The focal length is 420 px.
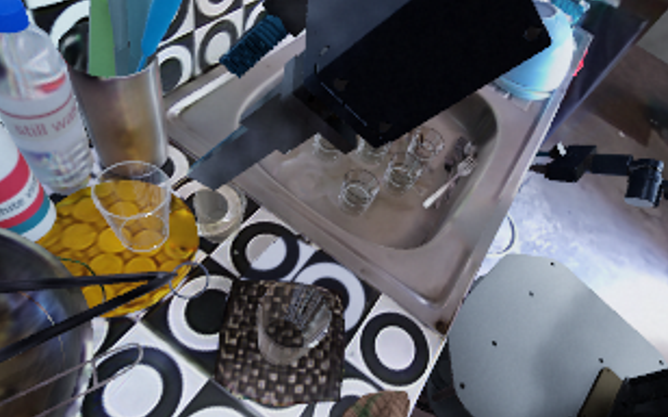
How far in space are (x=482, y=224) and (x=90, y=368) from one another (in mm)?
528

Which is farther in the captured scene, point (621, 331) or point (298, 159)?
point (621, 331)

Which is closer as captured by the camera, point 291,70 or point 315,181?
point 291,70

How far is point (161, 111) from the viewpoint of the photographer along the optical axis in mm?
510

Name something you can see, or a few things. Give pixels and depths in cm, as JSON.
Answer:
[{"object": "blue-capped clear water bottle", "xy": [44, 92], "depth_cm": 40.0}, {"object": "large glass", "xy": [285, 309], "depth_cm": 46.7}]

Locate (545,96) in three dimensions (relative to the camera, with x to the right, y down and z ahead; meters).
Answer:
(0.461, -0.241, 0.882)

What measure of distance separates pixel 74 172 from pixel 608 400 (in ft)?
3.735

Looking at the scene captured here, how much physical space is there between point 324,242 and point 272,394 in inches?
7.69

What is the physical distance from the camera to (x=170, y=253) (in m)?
0.503

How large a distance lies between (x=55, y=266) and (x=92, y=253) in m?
0.094

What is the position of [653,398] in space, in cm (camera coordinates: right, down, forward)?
(66.8, 39.5, 82.3)

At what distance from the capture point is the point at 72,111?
0.440 meters

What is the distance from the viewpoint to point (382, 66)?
14.1 centimetres

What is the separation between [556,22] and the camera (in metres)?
0.780

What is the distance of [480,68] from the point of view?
0.141 meters

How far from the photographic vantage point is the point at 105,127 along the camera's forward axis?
479 millimetres

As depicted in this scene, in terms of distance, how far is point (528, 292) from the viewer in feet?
3.512

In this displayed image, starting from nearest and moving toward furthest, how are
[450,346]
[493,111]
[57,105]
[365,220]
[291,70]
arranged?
[291,70] → [57,105] → [365,220] → [493,111] → [450,346]
